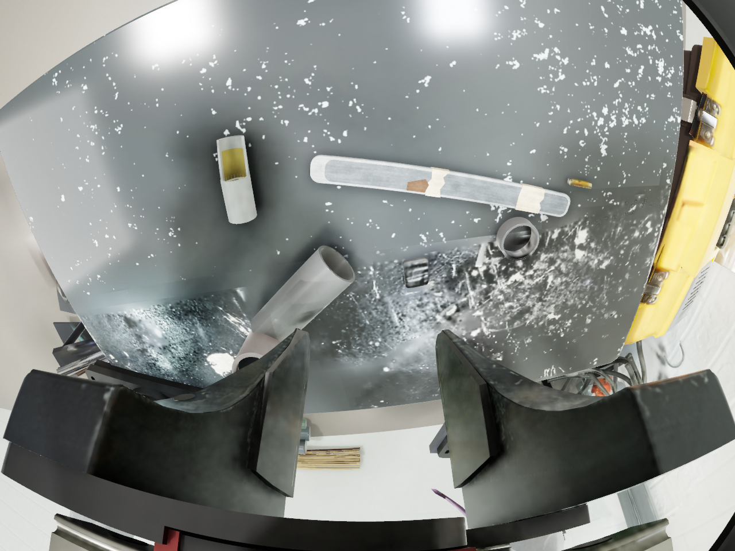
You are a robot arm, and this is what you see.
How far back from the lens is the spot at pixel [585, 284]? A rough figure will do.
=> Roughly 0.30 metres from the viewpoint.
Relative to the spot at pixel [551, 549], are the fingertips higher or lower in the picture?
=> In the picture, the fingertips appear higher than the spot at pixel [551, 549].
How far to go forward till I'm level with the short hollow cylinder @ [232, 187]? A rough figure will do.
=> 0.11 metres.
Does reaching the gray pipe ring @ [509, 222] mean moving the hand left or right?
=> Should be right.
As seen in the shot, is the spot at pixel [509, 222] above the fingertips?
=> Yes.
